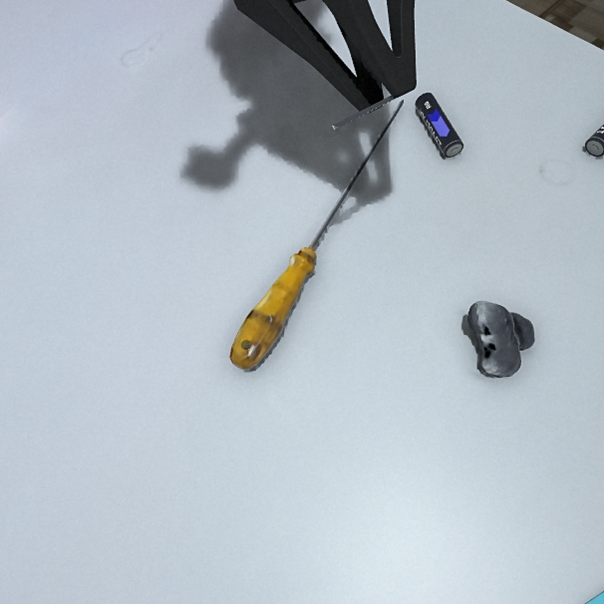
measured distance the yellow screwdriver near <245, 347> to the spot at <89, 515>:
4.6 in
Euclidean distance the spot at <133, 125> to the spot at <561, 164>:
12.2 in
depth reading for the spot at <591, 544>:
9.2 in
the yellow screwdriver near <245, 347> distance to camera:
11.3 in
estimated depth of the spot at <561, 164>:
12.5 in
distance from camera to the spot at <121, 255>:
13.2 in
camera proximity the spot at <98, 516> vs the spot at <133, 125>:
the spot at <98, 516>
